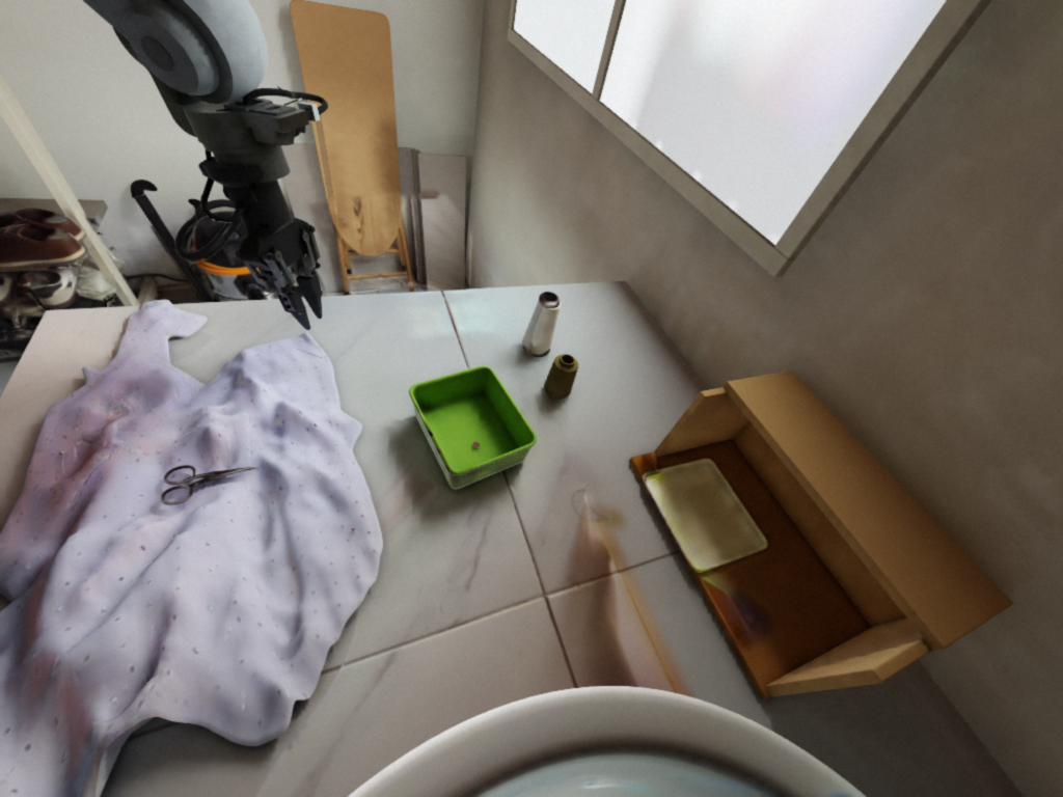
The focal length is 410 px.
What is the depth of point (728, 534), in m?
0.534
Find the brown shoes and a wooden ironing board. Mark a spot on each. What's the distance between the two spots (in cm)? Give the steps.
Brown shoes: at (27, 239), depth ≈ 115.1 cm
Wooden ironing board: at (366, 194), depth ≈ 169.0 cm
Offset across the image ≈ 84.4 cm
Depth offset = 169.0 - 115.1 = 53.9 cm
Total distance = √(offset across the image² + depth offset²) = √(84.4² + 53.9²) = 100.1 cm
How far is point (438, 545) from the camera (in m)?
0.470
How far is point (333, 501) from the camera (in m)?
0.468
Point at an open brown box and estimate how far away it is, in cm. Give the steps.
Position in the image: (788, 603)
Edges: (699, 588), (895, 479)
Span in pixels = √((895 - 699)² + (588 - 479)²) = 224 px
Physical span ≈ 24.5 cm
Distance = focal length · physical span / span in pixels = 410 · 24.5 / 224 = 44.8 cm
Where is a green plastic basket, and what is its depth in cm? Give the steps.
Position in the image: (452, 396)
Edges: (450, 373), (498, 472)
Span in pixels = √((498 - 450)² + (472 - 373)²) = 110 px
Physical span ≈ 15.3 cm
Distance = focal length · physical span / span in pixels = 410 · 15.3 / 110 = 57.0 cm
